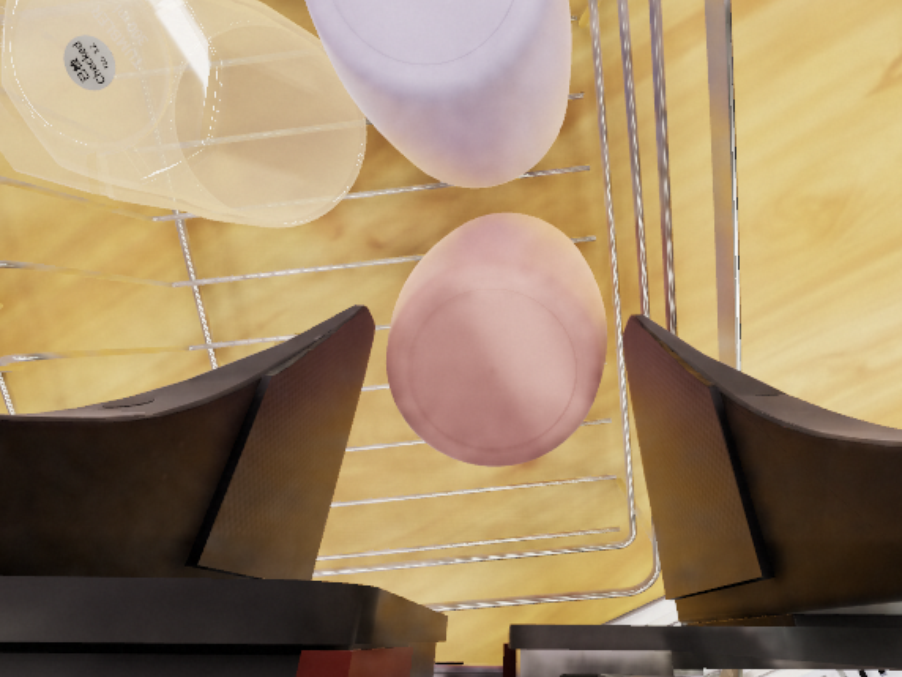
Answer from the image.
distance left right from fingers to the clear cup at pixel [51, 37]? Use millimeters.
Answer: 110 mm to the left
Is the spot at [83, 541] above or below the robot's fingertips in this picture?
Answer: below
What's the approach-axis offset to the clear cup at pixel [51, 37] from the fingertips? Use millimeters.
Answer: 42 mm
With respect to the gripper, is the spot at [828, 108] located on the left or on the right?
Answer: right
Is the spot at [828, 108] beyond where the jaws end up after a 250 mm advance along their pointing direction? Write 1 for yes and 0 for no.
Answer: 0
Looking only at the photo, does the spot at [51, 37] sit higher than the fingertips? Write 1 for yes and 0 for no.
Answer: 1
